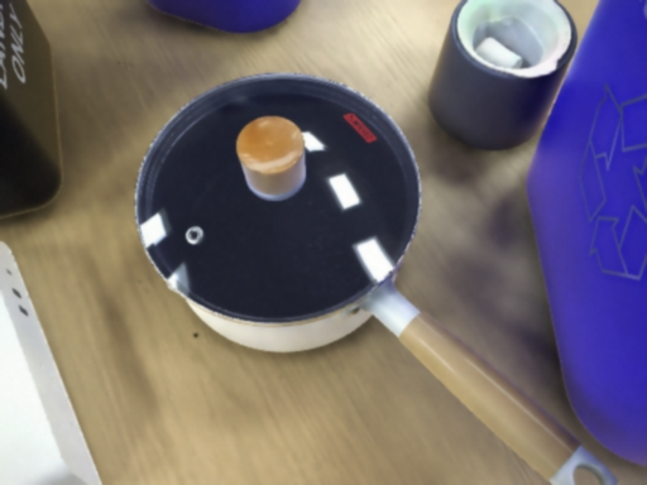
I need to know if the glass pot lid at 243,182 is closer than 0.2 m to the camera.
no
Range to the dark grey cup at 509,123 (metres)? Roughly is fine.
0.42 m
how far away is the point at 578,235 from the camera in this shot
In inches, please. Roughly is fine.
13 in
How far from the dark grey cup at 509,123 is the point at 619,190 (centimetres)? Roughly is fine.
16 cm
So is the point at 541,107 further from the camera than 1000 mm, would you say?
no
